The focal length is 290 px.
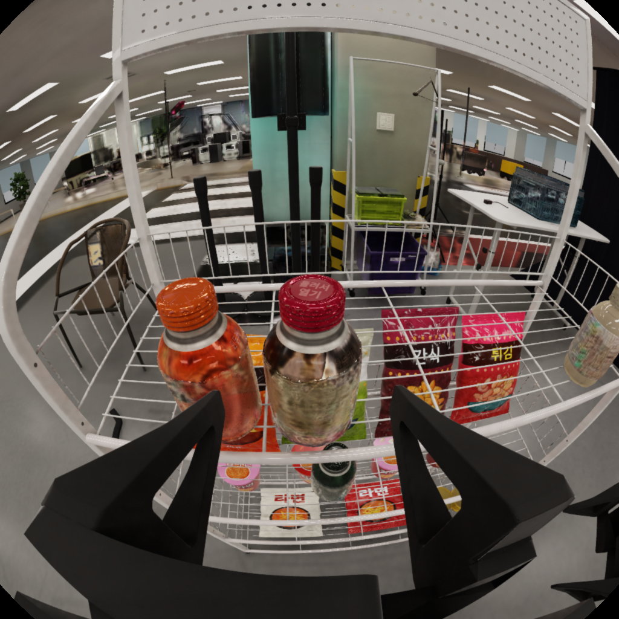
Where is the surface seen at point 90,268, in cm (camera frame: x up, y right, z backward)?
(27.1, -143.4, -147.1)

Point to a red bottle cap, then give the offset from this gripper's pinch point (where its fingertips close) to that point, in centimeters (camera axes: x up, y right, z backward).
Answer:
[320,304], offset (4.0, 0.7, -3.4)

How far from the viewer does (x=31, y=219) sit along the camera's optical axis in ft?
0.449

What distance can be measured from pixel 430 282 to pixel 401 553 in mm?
916

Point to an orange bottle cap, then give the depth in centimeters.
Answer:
[189,304], 14.7 centimeters

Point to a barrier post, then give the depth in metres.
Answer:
(257, 183), 1.357 metres

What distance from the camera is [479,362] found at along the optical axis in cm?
44.3

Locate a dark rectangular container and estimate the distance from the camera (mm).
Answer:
(525, 174), 1189 mm

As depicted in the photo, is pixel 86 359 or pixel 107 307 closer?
pixel 107 307

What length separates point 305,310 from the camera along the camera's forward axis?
144mm

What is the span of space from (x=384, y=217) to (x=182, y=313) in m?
1.732

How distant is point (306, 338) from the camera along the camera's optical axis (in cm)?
15.7

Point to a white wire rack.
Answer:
[13,338]

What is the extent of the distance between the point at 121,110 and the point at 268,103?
3.141 ft

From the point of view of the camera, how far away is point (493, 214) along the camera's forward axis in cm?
111.9

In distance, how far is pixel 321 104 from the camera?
1.010 m

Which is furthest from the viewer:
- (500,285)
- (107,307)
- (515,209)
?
(515,209)

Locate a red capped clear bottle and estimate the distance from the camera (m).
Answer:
(329, 362), 0.158 m

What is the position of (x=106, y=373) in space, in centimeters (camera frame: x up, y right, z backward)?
(-36.7, -116.0, -131.3)

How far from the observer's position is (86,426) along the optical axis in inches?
7.65

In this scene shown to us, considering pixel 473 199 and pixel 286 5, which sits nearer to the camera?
pixel 286 5

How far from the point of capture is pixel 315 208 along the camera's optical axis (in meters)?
1.476

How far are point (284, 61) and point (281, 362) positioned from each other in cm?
123.5
